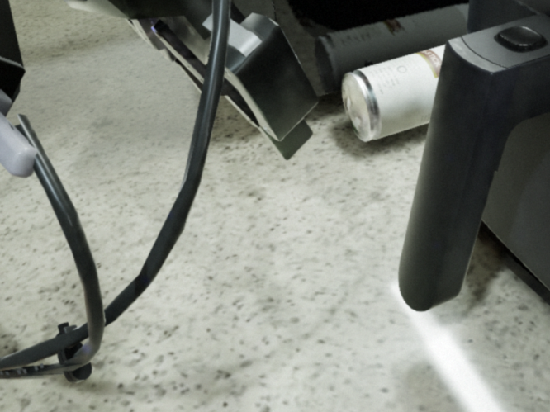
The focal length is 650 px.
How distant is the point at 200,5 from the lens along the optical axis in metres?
0.26

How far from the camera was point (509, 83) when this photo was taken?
23.6 centimetres

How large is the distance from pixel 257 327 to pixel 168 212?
0.414 feet

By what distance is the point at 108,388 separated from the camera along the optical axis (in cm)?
34.7

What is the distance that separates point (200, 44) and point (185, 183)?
0.342ft

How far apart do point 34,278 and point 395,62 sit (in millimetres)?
281

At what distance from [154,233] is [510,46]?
0.887 feet

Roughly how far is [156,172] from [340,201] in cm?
14.5

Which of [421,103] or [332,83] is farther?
[332,83]

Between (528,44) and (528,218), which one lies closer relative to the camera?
(528,44)

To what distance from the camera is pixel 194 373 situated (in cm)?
34.5

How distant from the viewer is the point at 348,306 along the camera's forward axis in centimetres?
36.3

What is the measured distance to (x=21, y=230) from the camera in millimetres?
460

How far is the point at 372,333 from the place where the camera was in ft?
1.14

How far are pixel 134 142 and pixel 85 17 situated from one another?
11.74 inches

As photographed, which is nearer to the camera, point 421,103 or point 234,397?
point 234,397

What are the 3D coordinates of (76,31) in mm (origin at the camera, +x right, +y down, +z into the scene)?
(-217, -192, 724)

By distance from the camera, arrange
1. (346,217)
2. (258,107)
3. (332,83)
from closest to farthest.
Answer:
(258,107), (346,217), (332,83)

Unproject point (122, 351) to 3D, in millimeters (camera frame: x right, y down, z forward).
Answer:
(-81, 78, 364)

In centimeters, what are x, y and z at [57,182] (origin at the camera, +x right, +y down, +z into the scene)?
(-5.8, -0.7, 17.9)

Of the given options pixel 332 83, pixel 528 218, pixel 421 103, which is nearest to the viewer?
pixel 528 218

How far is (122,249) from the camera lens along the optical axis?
42.9cm

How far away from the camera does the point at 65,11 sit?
30.56 inches
